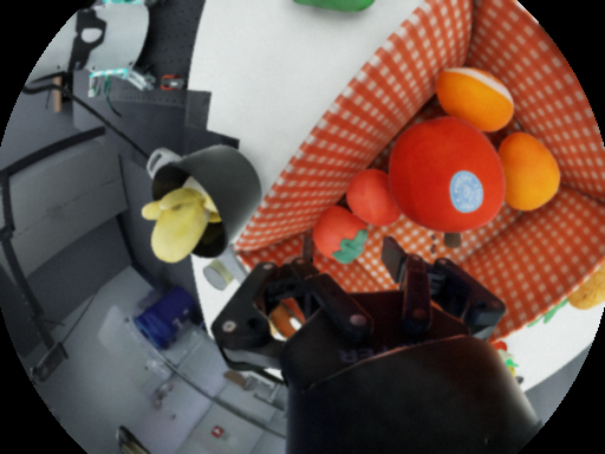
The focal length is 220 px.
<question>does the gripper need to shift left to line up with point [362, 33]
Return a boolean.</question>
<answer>False</answer>
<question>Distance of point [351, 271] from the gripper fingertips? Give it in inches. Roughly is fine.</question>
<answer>2 in.</answer>
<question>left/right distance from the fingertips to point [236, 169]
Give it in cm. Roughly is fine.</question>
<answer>Left: 10 cm.</answer>
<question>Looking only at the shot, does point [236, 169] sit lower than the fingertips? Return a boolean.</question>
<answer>False.</answer>
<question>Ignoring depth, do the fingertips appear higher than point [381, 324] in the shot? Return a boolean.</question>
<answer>True.</answer>
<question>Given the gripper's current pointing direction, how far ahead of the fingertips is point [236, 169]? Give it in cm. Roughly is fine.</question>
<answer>5 cm.</answer>
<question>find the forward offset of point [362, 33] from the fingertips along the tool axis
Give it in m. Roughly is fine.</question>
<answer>0.03 m.</answer>
